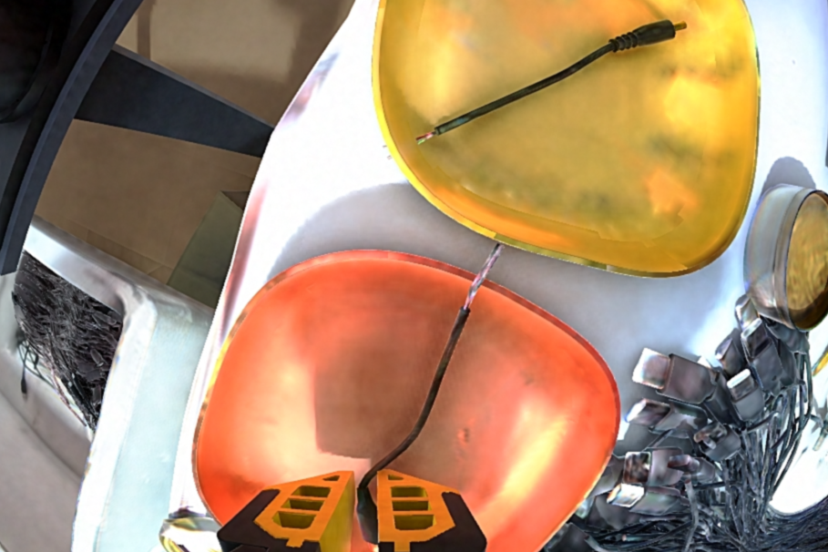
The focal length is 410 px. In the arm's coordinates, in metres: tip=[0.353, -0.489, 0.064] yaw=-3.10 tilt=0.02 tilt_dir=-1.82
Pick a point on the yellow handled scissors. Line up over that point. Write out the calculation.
Yellow handled scissors: at (172, 528)
Where the gripper would land: (369, 461)
Offset right in the image: about -0.101 m
Offset up in the image: about -0.052 m
Image right, in the arm's axes = (cos(yaw), sin(yaw)) = (cos(-3.10), sin(-3.10)) = (-0.999, -0.042)
Image up, in the arm's axes = (-sin(yaw), cos(yaw)) = (0.042, -0.999)
Move = offset right * image right + offset up * image up = -0.101 * (-0.999, -0.042) + (-0.052) * (0.042, -0.999) = (0.099, 0.056) m
Goal = tip + move = (0.353, -0.489) + (0.099, 0.056) = (0.452, -0.433) m
Length of the move = sqrt(0.099^2 + 0.056^2) = 0.114 m
Lined up before moving (within 0.02 m)? 0.114 >= 0.02, so no
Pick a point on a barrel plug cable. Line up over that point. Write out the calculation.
Barrel plug cable: at (626, 40)
Where the gripper would land: (369, 461)
Offset right in the image: about 0.096 m
Offset up in the image: about 0.168 m
Image right, in the arm's axes = (cos(yaw), sin(yaw)) = (cos(-3.10), sin(-3.10)) = (-0.999, -0.042)
Image up, in the arm's axes = (-sin(yaw), cos(yaw)) = (0.042, -0.999)
Move = offset right * image right + offset up * image up = 0.096 * (-0.999, -0.042) + 0.168 * (0.042, -0.999) = (-0.089, -0.172) m
Goal = tip + move = (0.353, -0.489) + (-0.089, -0.172) = (0.264, -0.661) m
Length of the move = sqrt((-0.089)^2 + (-0.172)^2) = 0.194 m
Lined up before moving (within 0.02 m)? 0.194 >= 0.02, so no
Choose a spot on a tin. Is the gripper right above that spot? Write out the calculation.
Tin: at (792, 258)
Where the gripper would land: (369, 461)
Offset right in the image: about 0.198 m
Offset up in the image: about 0.087 m
Image right, in the arm's axes = (cos(yaw), sin(yaw)) = (cos(-3.10), sin(-3.10)) = (-0.999, -0.042)
Image up, in the arm's axes = (-sin(yaw), cos(yaw)) = (0.042, -0.999)
Move = offset right * image right + offset up * image up = 0.198 * (-0.999, -0.042) + 0.087 * (0.042, -0.999) = (-0.194, -0.095) m
Goal = tip + move = (0.353, -0.489) + (-0.194, -0.095) = (0.159, -0.584) m
Length of the move = sqrt((-0.194)^2 + (-0.095)^2) = 0.216 m
Lined up (within 0.02 m)? 0.216 >= 0.02, so no
